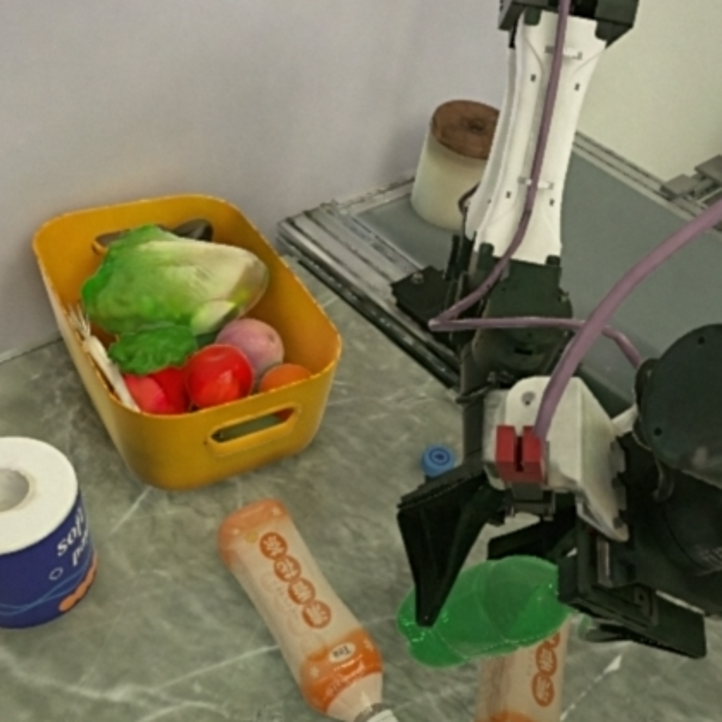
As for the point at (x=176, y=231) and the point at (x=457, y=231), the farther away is the point at (x=457, y=231).
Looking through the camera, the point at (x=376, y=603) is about 693 mm away.
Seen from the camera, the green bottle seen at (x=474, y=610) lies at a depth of 513 mm.
